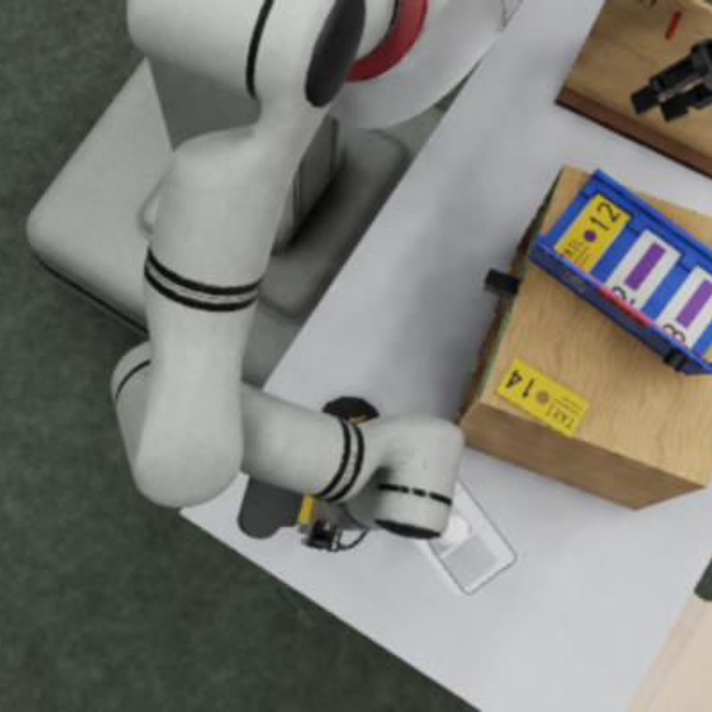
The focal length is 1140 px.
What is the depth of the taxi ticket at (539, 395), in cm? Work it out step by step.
Physical size ~ 7.6 cm
Edge pixels: (505, 375), (580, 421)
Apparent size = sqrt((580 - 505)**2 + (421 - 375)**2) = 88 px
Depth = focal length * physical size / apparent size = 1140 * 7.6 / 88 = 98.5 cm
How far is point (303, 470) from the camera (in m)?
0.763
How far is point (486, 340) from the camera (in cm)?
122.8
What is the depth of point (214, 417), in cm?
67.8
